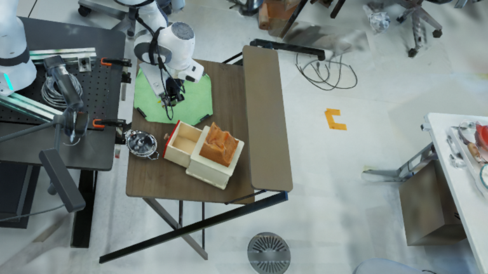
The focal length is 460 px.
Query: Before I pick it up, is the silver pot lid at (143, 144) wider than 0.19 meters? Yes or no?
Result: no
Query: The dark grey handheld controller at (73, 85): how wide?
Result: 0.11 meters
Query: Using depth, how far is the silver pot lid at (143, 144) from the dark grey handheld controller at (73, 85)?
Result: 0.30 meters
Query: Quick question, how long is the dark grey handheld controller at (73, 85)?
Result: 0.17 meters
